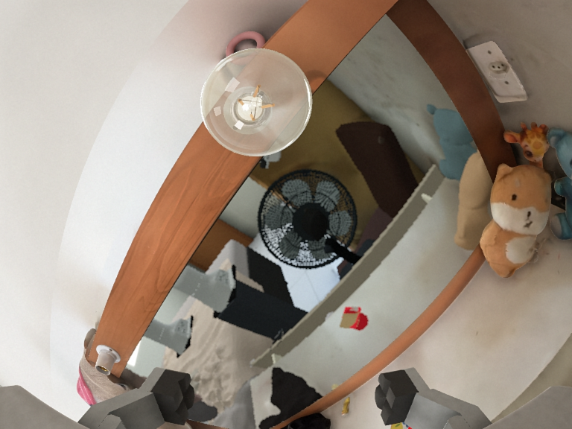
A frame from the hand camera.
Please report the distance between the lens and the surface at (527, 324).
Depth: 285 mm.

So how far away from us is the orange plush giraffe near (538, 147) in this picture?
Looks like 272 mm.

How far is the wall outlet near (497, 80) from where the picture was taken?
Estimated at 255 mm.

